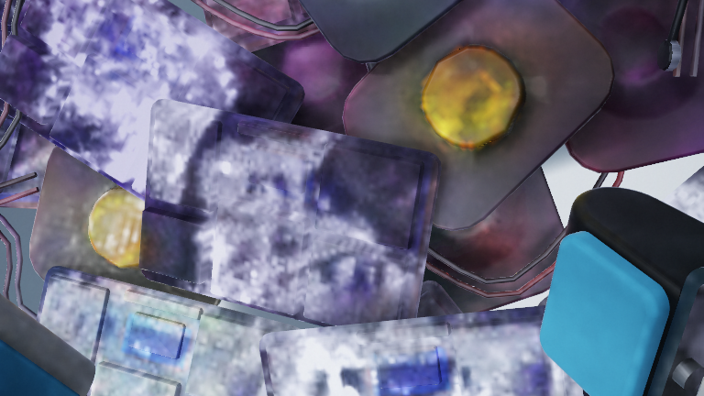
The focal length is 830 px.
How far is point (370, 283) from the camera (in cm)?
17.1
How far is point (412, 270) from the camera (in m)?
0.17
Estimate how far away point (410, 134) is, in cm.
16.6
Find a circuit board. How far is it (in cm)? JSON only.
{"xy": [253, 197], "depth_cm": 17.7}
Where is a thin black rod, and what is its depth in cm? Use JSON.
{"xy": [666, 60], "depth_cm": 16.1}
